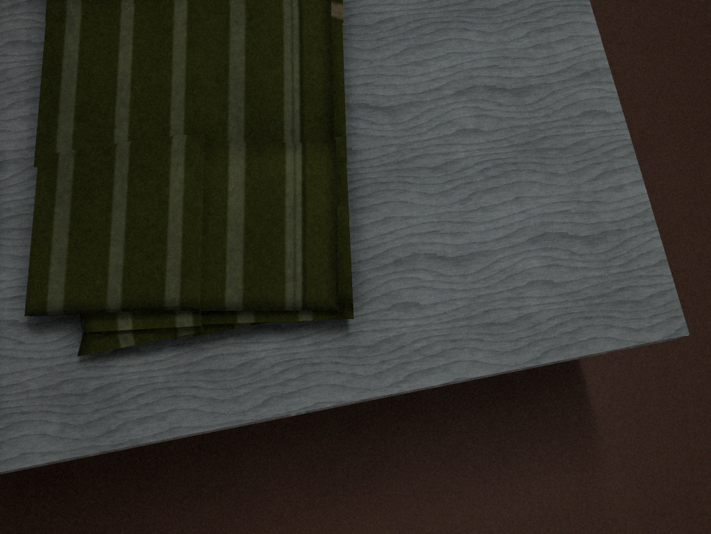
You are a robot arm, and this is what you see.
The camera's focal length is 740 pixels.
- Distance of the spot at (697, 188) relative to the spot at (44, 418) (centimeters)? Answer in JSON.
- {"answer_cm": 40}
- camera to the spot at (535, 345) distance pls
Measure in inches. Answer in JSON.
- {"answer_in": 13}
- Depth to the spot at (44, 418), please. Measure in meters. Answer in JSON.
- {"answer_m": 0.32}
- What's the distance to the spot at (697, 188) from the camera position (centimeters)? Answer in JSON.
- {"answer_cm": 47}
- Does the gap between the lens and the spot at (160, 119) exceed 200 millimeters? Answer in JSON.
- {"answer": true}
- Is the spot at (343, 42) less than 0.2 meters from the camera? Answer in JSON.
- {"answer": false}
